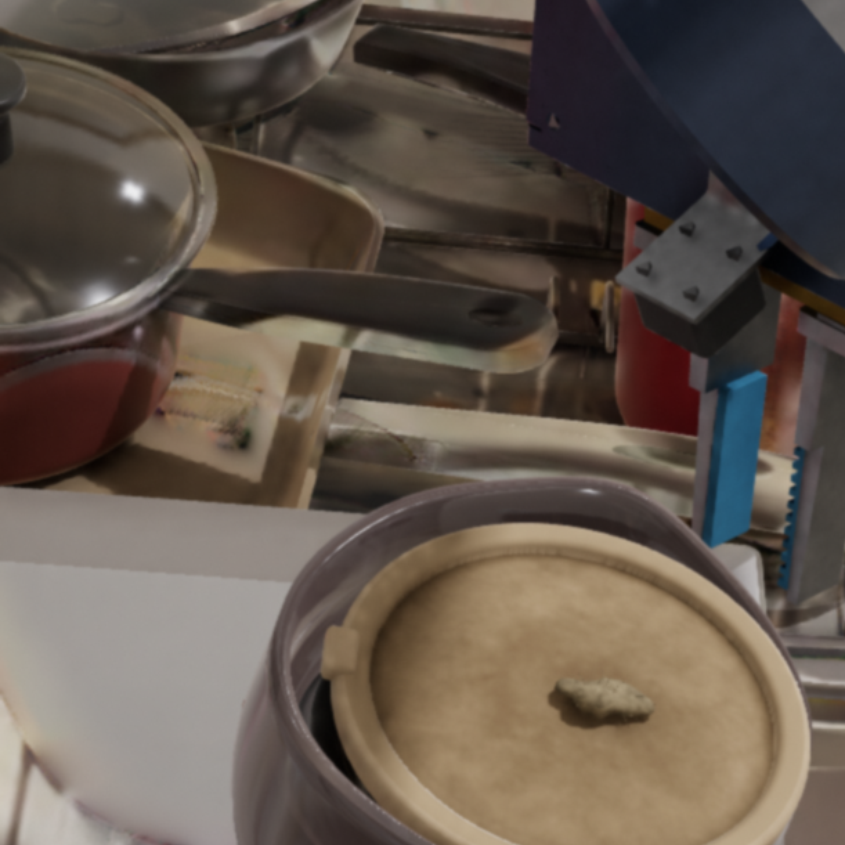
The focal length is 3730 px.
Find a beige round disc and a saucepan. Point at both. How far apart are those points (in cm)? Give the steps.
Beige round disc: at (721, 719), depth: about 76.4 cm
Saucepan: at (75, 386), depth: about 128.5 cm
Difference in the image plane: about 23.5 cm
Depth difference = 128.5 - 76.4 = 52.1 cm
Straight-line distance = sqrt(difference in the image plane^2 + depth difference^2) = sqrt(23.5^2 + 52.1^2) = 57.2 cm
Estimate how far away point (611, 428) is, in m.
1.294
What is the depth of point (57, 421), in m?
1.290
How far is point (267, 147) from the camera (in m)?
1.610
